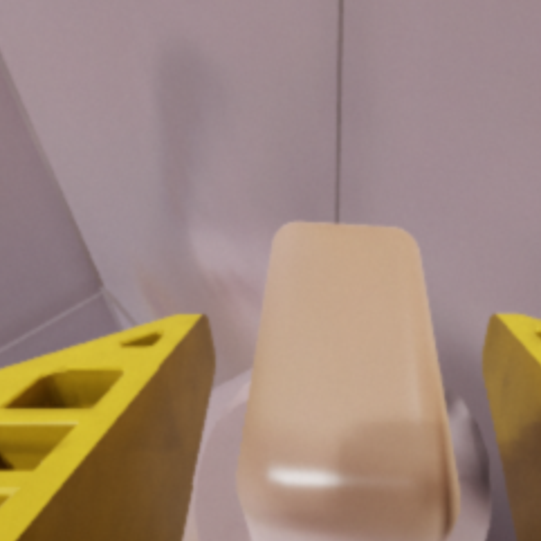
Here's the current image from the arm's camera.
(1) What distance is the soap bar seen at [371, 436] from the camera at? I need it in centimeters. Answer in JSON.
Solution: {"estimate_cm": 7.2}
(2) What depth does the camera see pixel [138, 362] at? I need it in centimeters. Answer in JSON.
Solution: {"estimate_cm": 7.7}
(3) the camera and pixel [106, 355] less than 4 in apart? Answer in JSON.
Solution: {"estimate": true}
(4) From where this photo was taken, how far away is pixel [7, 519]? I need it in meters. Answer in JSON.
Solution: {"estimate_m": 0.050}
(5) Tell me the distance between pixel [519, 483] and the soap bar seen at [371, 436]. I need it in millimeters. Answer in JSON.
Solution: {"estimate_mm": 27}
